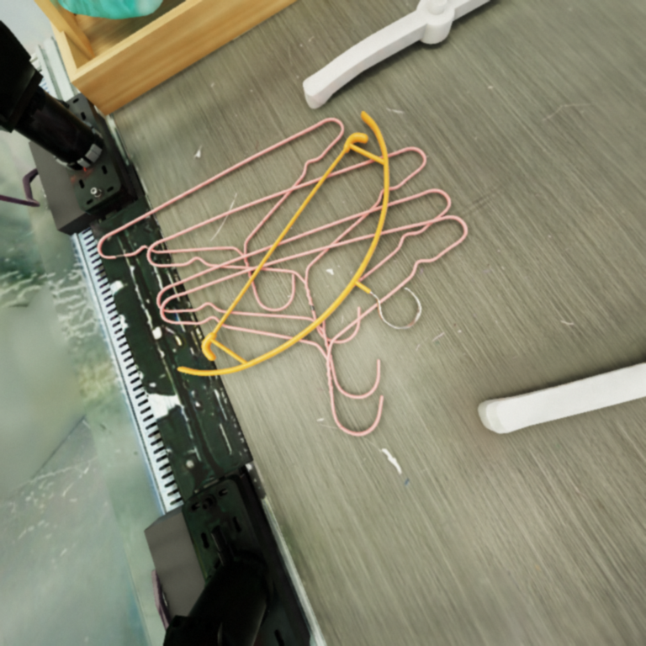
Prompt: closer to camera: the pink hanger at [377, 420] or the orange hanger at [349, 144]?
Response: the pink hanger

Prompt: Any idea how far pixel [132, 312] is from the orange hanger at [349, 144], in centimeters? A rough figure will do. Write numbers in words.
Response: thirty-eight centimetres

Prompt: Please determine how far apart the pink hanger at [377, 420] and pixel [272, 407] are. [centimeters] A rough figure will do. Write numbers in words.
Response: thirteen centimetres

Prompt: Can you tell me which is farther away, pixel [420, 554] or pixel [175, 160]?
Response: pixel [175, 160]

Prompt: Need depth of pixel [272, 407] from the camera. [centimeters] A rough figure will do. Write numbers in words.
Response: twenty-six centimetres

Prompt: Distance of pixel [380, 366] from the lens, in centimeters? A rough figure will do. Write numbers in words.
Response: twenty-five centimetres

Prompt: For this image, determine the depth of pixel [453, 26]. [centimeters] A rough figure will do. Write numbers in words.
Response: twenty-nine centimetres

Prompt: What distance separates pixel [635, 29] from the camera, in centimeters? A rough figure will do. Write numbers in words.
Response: twenty-six centimetres

